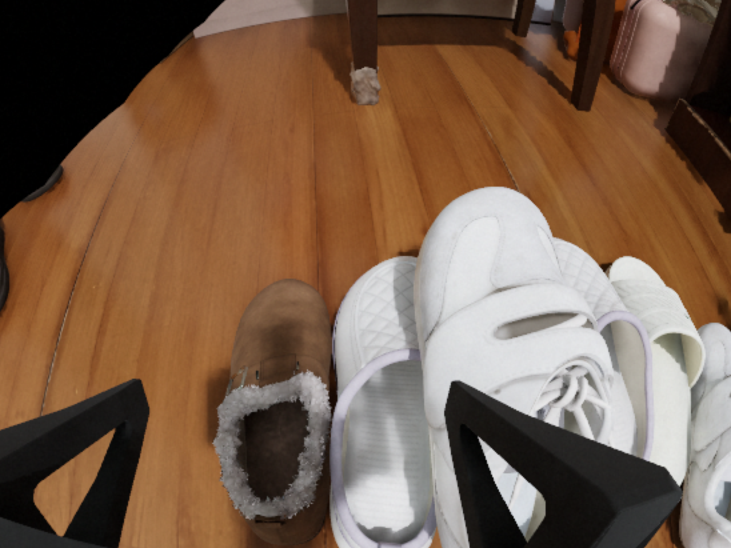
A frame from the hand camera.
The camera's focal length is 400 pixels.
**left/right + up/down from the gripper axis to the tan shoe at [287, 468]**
left 16 mm / down 173 mm

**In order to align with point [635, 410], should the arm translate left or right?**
right

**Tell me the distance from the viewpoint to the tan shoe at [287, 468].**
roughly 306 mm

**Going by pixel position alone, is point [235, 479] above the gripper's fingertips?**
no

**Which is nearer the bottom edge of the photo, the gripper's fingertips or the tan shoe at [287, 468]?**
the tan shoe at [287, 468]

